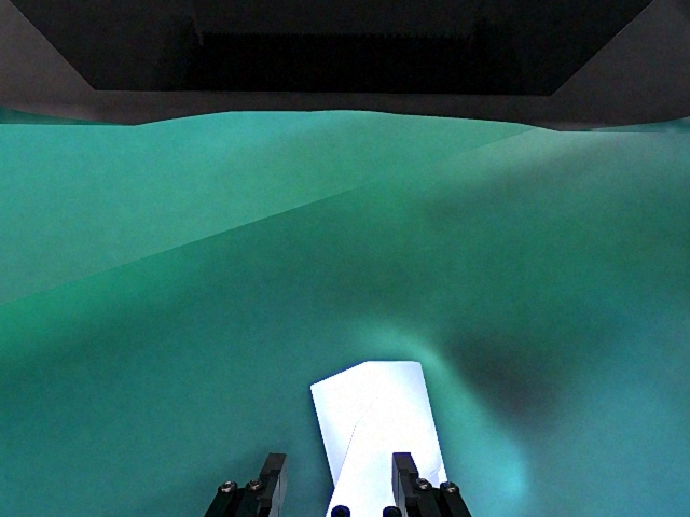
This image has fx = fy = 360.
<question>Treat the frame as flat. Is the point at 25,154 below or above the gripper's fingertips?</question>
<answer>above</answer>
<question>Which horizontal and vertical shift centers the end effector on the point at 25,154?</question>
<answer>9.6 inches to the left and 7.2 inches up</answer>
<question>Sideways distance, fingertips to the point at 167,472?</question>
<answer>3.3 inches to the left</answer>
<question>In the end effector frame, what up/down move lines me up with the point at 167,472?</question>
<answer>0.3 inches down</answer>
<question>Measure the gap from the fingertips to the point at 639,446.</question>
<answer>6.2 inches</answer>
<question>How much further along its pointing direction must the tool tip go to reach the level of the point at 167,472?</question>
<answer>0.5 inches</answer>
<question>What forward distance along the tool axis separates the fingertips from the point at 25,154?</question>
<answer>4.2 inches</answer>
